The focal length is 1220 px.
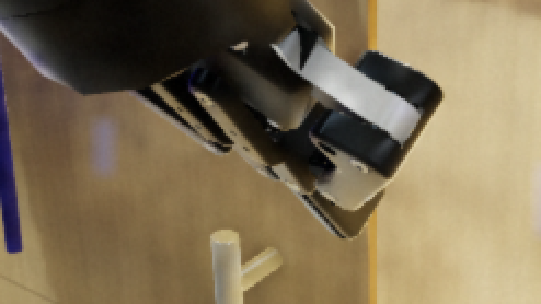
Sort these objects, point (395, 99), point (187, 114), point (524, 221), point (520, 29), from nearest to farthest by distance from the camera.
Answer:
point (395, 99) → point (187, 114) → point (520, 29) → point (524, 221)

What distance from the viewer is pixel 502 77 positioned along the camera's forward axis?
43.6cm

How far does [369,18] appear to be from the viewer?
0.467m

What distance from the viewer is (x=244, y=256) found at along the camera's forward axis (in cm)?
57.2

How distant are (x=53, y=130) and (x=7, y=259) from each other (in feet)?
0.385

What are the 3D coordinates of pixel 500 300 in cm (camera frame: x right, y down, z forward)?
(9.1, 5.9, 47.8)

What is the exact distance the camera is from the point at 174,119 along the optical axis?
36.9 centimetres

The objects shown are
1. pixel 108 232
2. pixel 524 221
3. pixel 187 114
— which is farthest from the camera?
pixel 108 232

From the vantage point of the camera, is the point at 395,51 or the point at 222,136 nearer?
the point at 222,136

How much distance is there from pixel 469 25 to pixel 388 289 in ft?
0.439

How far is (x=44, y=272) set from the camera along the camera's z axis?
0.693 meters

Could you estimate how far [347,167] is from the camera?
0.303m

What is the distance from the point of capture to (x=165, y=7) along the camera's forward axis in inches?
10.40

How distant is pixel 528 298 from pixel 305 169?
0.522ft

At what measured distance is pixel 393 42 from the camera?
46.3 centimetres

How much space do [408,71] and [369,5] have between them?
0.568 ft

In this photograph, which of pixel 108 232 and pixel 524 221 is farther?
pixel 108 232

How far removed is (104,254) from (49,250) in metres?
0.048

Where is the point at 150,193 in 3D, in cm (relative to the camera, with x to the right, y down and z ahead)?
(-5.9, 2.0, 60.0)

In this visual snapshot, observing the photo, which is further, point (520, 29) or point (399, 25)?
point (399, 25)

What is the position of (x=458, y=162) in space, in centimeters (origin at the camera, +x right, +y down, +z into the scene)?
(7.2, 0.4, 46.4)

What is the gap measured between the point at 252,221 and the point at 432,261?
0.099 metres

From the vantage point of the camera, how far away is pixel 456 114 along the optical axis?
0.456 metres
